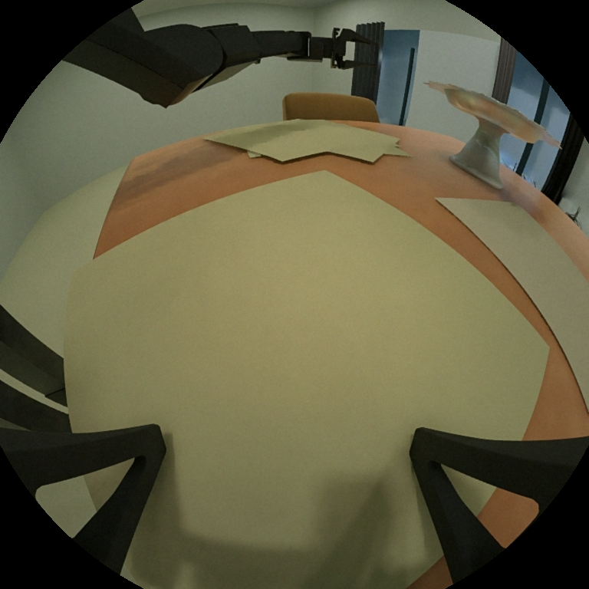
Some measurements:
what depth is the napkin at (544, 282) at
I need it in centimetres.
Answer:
approx. 13.2 centimetres
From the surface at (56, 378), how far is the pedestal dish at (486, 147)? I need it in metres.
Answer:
approx. 0.850 metres
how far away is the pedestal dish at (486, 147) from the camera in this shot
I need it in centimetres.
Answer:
approx. 26.7 centimetres
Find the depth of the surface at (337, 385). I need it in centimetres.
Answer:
approx. 8.9 centimetres
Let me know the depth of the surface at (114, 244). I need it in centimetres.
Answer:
approx. 15.6 centimetres
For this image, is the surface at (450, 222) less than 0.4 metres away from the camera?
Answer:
yep
